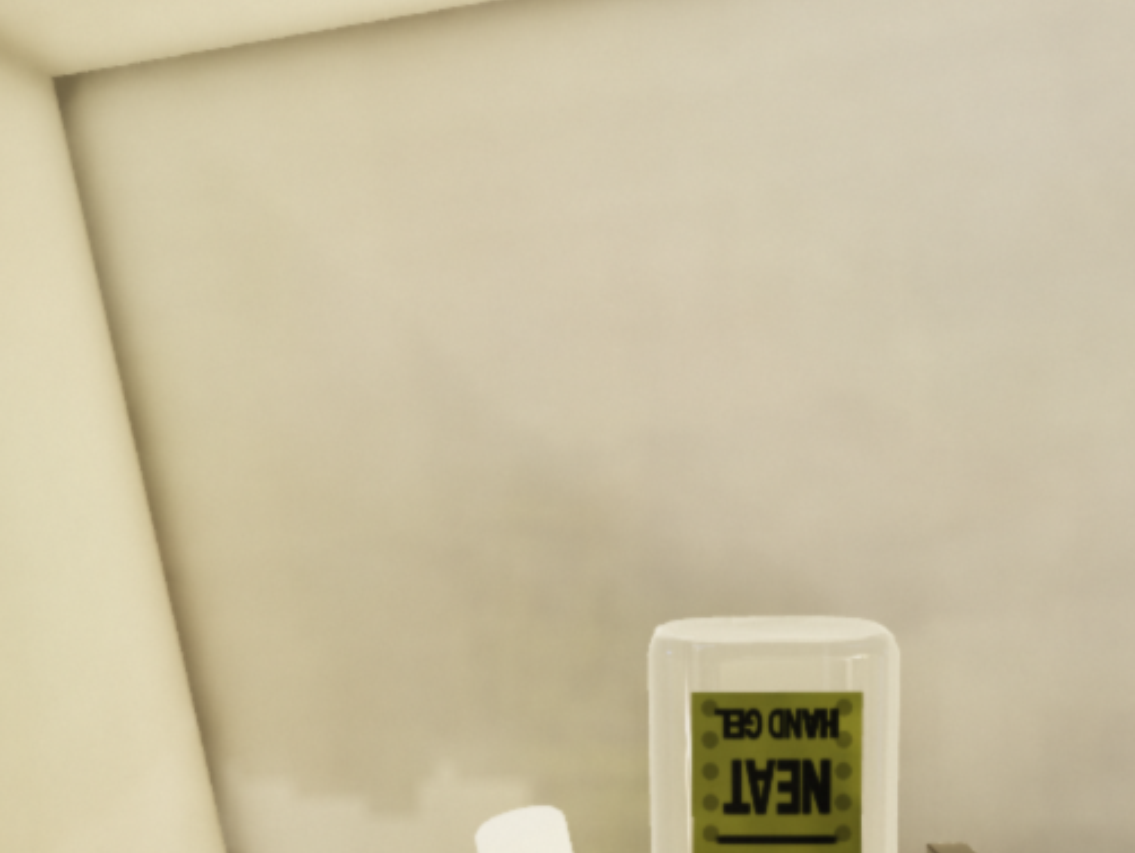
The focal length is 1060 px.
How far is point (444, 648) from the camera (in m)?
0.20
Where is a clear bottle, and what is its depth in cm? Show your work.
Location: (767, 743)
Edge pixels: (651, 833), (897, 833)
Apparent span = 897 − 651 = 246 px
Physical span ≈ 4.1 cm
Distance from the camera = focal length × physical span / apparent span = 1060 × 4.1 / 246 = 17.7 cm
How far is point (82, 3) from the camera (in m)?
0.17
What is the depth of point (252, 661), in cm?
20.5
